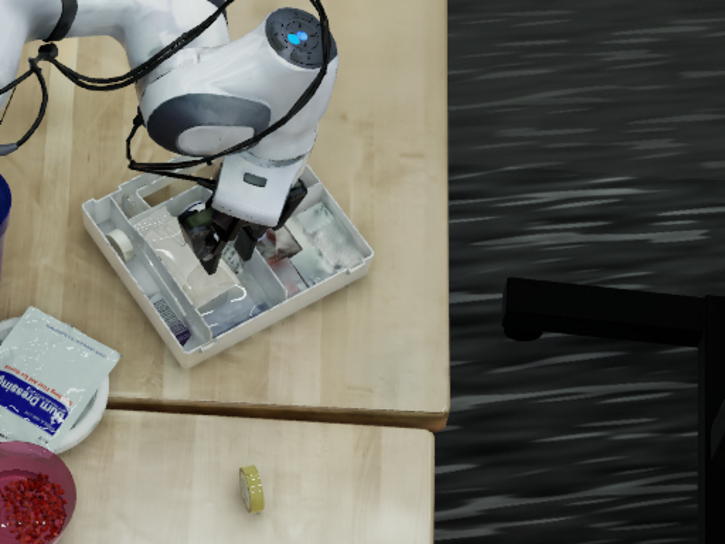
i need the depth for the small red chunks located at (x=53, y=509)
269 centimeters

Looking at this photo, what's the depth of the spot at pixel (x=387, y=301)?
287 centimeters

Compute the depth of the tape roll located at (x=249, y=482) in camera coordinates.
270 centimeters

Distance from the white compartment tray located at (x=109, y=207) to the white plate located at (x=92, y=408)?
24 centimeters

